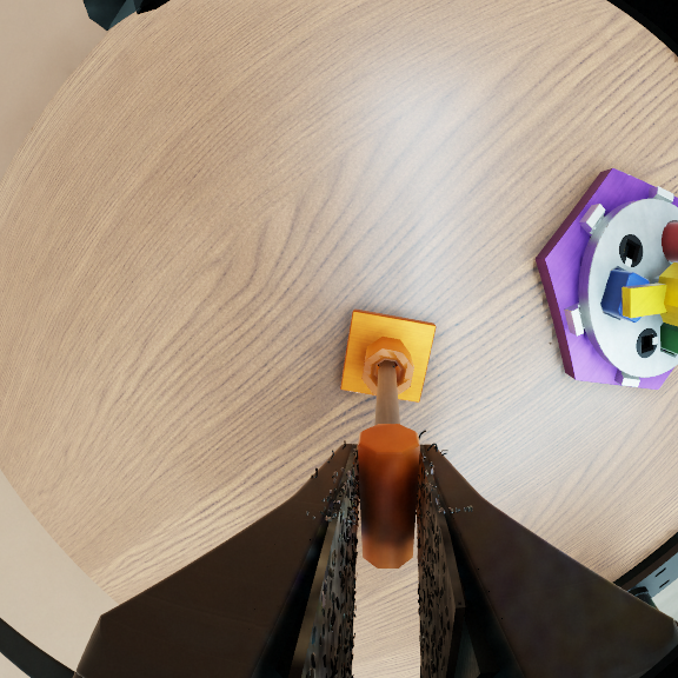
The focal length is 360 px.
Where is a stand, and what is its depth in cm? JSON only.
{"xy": [387, 331], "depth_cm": 21.0}
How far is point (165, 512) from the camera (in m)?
0.250
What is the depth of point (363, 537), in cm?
8.5
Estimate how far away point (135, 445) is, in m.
0.234
